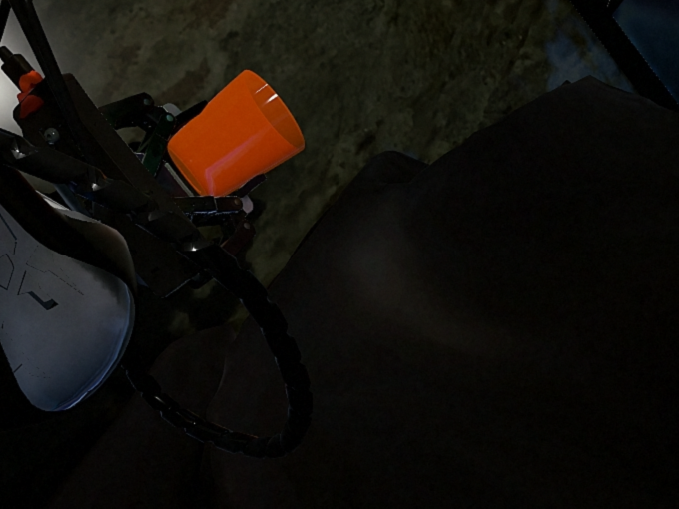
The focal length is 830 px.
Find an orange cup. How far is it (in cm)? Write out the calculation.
Location: (221, 137)
Edge pixels: (184, 176), (283, 102)
Span in the image = sqrt((283 - 184)**2 + (176 - 102)**2) = 124 px
Real span ~ 9.6 cm
Depth = focal length * real span / span in the image = 830 * 9.6 / 124 = 64.3 cm
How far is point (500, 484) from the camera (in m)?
0.372
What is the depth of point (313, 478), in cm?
50.4
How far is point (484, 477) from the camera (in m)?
0.383
